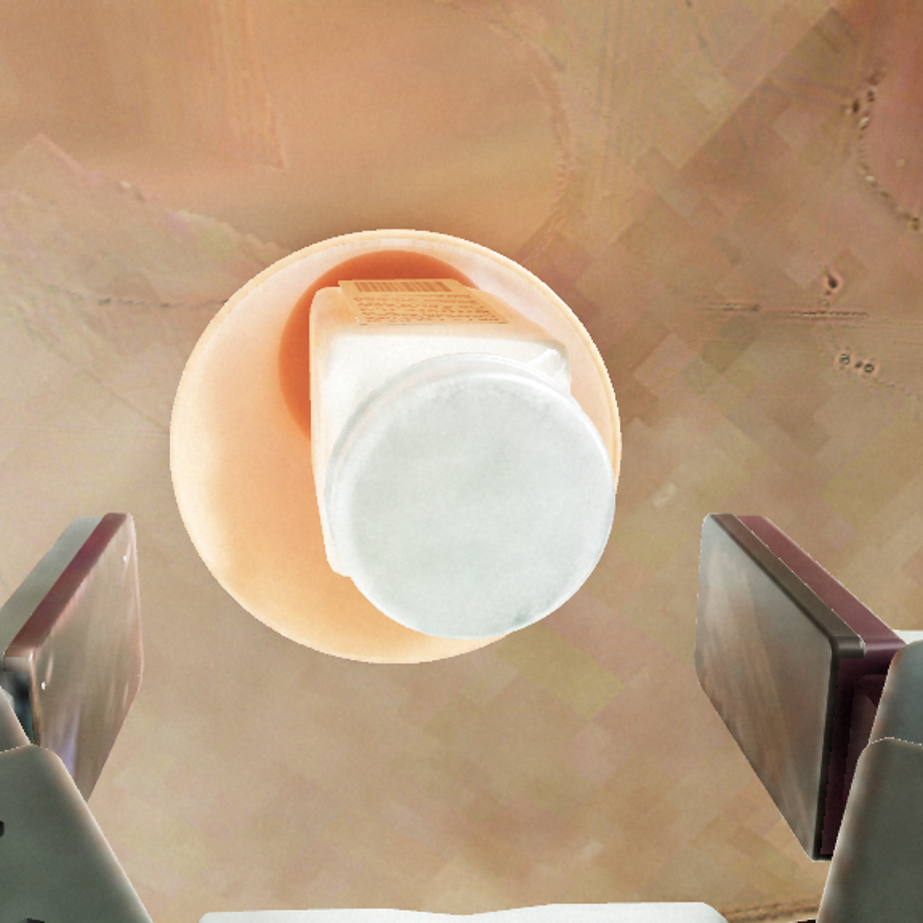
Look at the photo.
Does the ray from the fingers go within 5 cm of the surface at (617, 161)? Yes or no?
No.
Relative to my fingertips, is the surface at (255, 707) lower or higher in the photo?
Lower.
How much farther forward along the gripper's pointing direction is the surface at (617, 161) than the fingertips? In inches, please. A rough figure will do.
5
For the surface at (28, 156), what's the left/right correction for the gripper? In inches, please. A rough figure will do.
left by 3
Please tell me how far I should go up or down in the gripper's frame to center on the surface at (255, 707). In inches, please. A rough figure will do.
down by 4
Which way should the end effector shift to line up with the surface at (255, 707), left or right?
left
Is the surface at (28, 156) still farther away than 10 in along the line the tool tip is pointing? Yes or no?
No.
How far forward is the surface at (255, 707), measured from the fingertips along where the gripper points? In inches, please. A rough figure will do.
5
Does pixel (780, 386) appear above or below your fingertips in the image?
Above.
